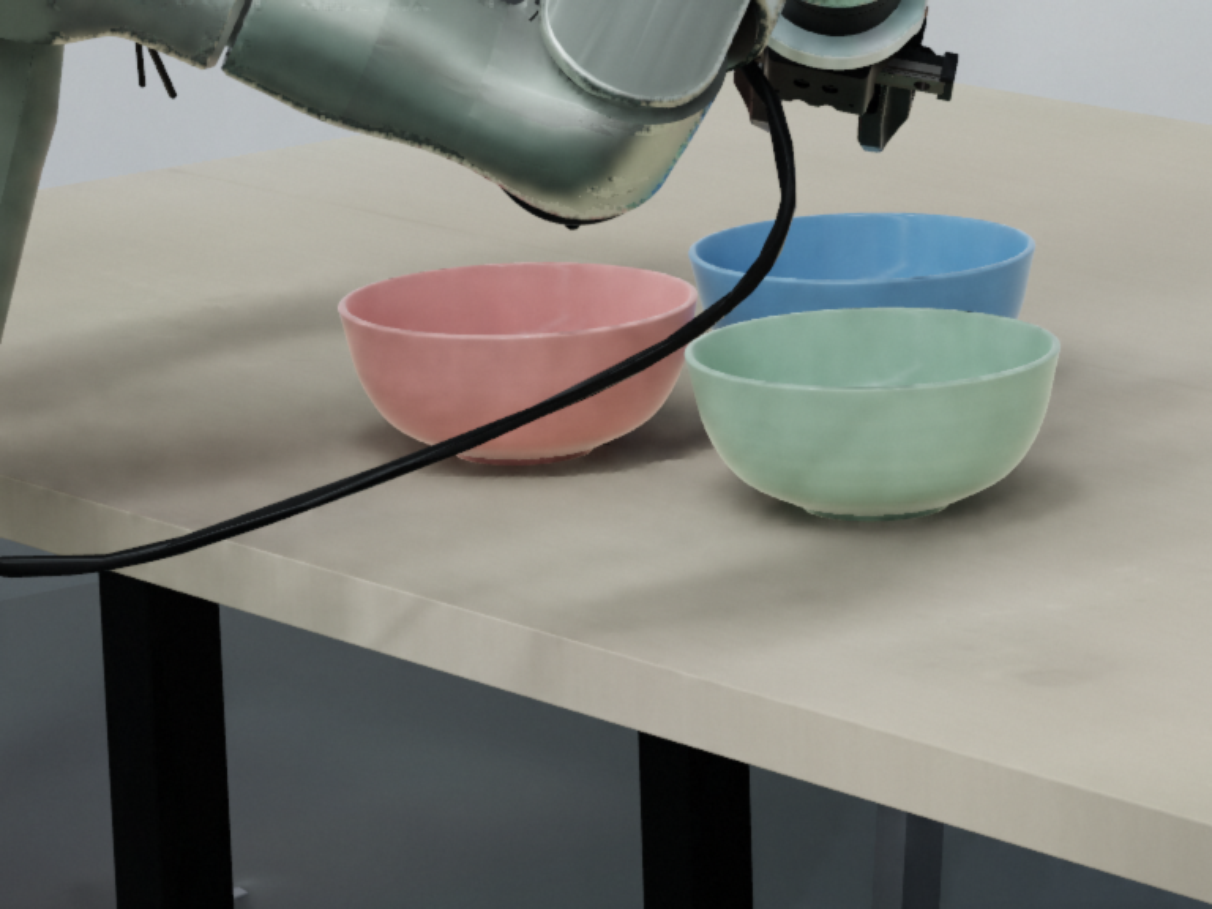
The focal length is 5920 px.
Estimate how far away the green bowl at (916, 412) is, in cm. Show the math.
Actual size ≈ 12.1 cm
Opposite edges: (699, 415), (1044, 415)
Size in the image = 1044 − 699 = 345 px
Distance from the camera = focal length × actual size ÷ size in the image = 5920 × 12.1 ÷ 345 = 207.6 cm
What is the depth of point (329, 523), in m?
2.102
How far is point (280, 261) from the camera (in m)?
2.558
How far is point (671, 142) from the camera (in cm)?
182.8
